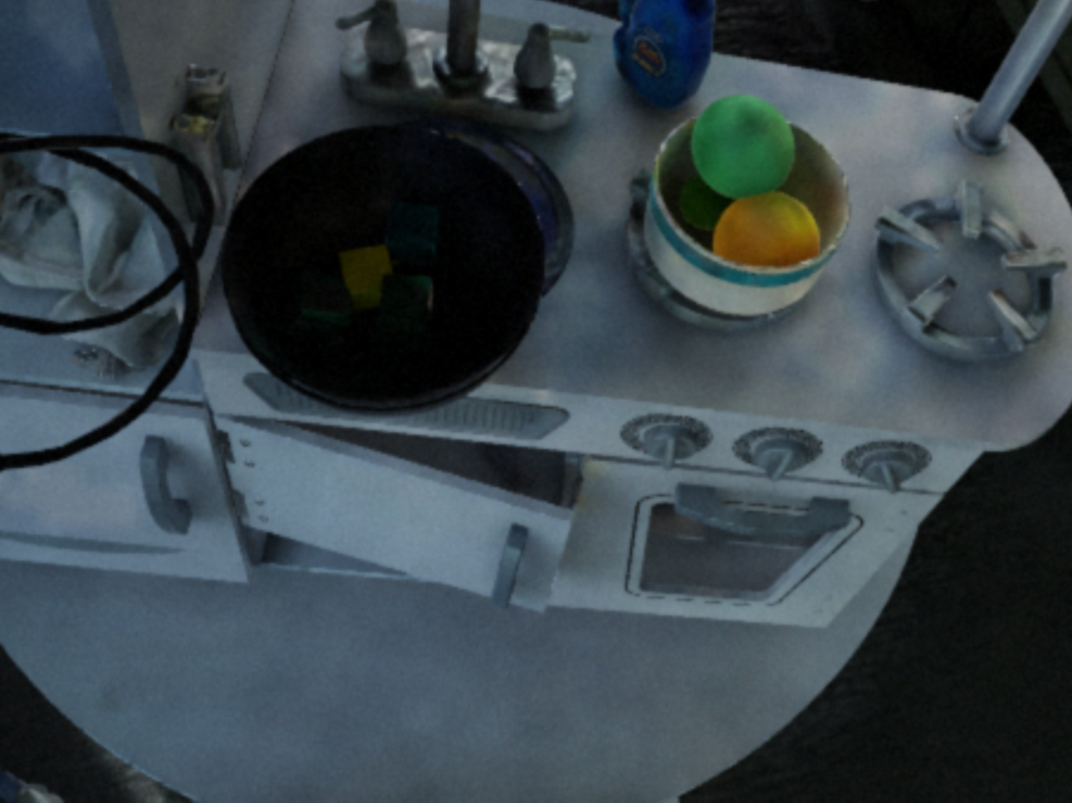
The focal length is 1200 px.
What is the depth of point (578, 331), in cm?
74.9
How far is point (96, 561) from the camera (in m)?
0.971
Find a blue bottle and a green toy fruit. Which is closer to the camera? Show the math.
Blue bottle: at (642, 51), depth ≈ 82.4 cm
Green toy fruit: at (761, 153), depth ≈ 70.3 cm
Comparison: 70.3 < 82.4
Closer: green toy fruit
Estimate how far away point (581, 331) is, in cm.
74.9
